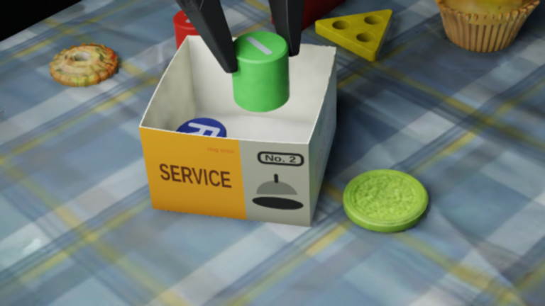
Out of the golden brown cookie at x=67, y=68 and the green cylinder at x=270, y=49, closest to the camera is the green cylinder.
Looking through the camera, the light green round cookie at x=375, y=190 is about 485 mm away.
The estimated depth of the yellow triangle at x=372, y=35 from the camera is 600 mm.
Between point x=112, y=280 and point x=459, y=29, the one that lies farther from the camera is point x=459, y=29.
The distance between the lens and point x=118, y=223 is 482 mm.
